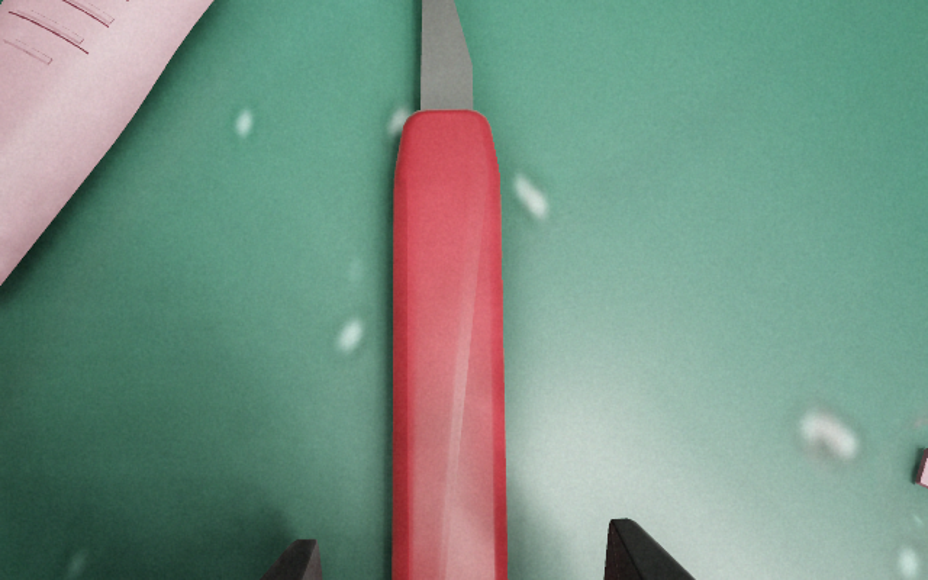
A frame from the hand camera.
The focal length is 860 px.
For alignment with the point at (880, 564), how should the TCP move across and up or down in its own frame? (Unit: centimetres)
Right: 6.5 centimeters, then down: 1.4 centimeters
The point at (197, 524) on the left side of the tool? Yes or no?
Yes
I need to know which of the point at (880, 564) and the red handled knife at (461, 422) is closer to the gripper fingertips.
The red handled knife
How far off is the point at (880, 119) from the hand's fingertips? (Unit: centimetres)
10.7 centimeters
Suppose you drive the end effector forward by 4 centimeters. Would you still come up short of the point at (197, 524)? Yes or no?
No
